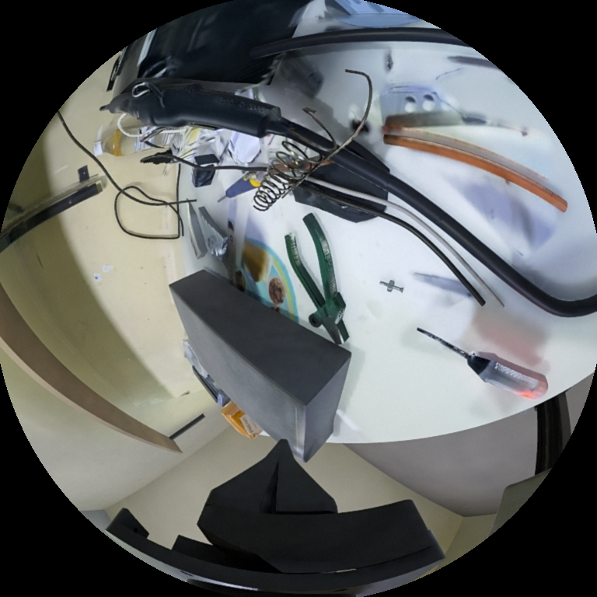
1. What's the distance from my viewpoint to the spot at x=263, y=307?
around 30.2 cm
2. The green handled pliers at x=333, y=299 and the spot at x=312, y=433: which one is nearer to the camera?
the green handled pliers at x=333, y=299
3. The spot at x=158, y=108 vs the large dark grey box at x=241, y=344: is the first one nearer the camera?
yes
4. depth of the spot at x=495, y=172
around 7.3 cm
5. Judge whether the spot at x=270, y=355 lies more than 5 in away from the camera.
yes
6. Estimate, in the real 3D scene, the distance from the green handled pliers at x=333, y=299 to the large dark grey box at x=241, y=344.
around 11.9 cm
